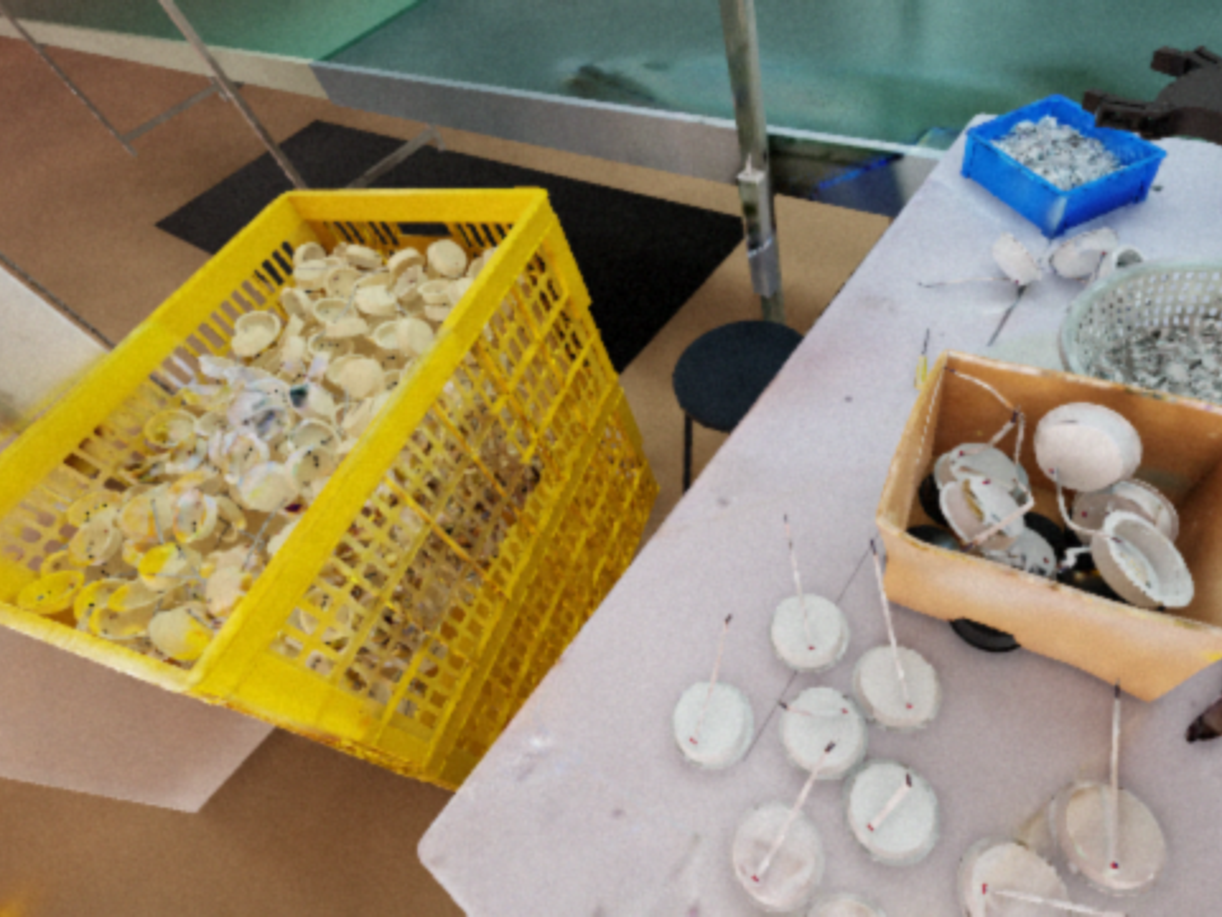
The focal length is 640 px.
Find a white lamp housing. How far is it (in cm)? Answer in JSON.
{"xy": [1024, 263], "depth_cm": 74.3}
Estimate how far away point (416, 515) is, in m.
0.912
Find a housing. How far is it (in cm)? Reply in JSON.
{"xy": [772, 859], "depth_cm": 47.6}
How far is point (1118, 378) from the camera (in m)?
0.652
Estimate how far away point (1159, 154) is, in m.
0.783
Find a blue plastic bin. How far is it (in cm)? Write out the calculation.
Pixel: (1093, 199)
Edge pixels: (975, 125), (1127, 205)
Size in the image = √((1127 - 975)² + (205 - 125)²) = 172 px
Real size ≈ 22.4 cm
Distance = focal length × real size / size in the image = 640 × 22.4 / 172 = 83.3 cm
